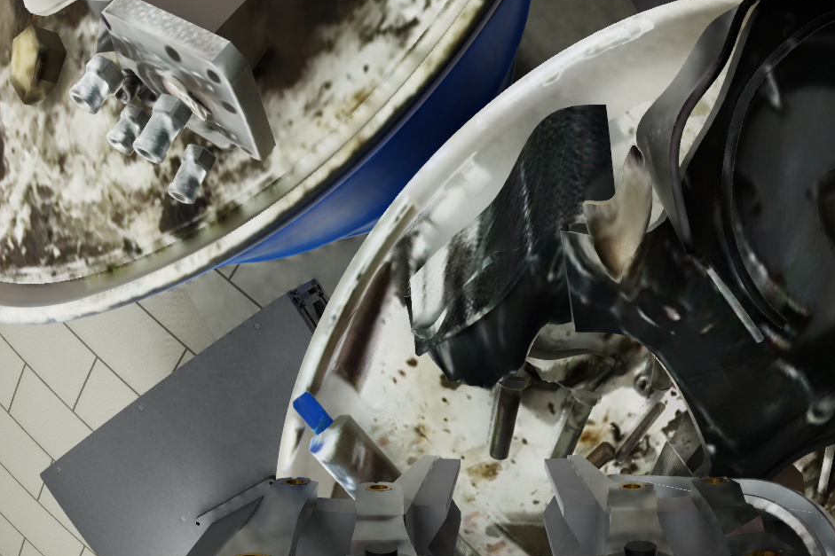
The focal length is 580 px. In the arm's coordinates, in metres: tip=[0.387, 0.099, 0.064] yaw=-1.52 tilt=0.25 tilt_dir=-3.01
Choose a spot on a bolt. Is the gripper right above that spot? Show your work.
Bolt: at (510, 403)
Where the gripper would land: (496, 399)
Error right in the image ≈ 0.006 m
Error up in the image ≈ 0.003 m
Image right, in the arm's axes = (cos(yaw), sin(yaw)) = (cos(-1.52), sin(-1.52)) = (0.051, -0.999)
Image up, in the arm's axes = (-sin(yaw), cos(yaw)) = (0.999, 0.051)
Move = error right * image right + error up * image up = 0.006 * (0.051, -0.999) + 0.003 * (0.999, 0.051) = (0.003, -0.006) m
New position = tip + move = (0.387, 0.099) + (0.003, -0.006) = (0.390, 0.093) m
Distance to move = sqrt(0.003^2 + (-0.006)^2) = 0.007 m
Lined up (within 0.02 m)? 0.007 < 0.02, so yes
